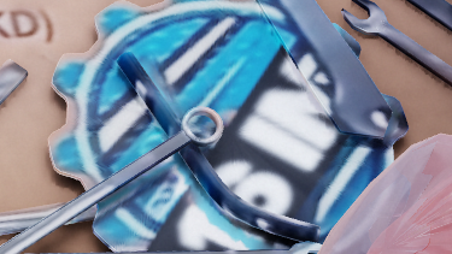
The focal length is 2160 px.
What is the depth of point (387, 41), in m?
1.310
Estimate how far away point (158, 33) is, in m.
1.273
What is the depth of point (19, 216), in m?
1.201
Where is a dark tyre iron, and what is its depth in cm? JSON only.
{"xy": [218, 187], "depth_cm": 121.5}
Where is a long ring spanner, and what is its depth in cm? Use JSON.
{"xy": [105, 192], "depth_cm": 120.0}
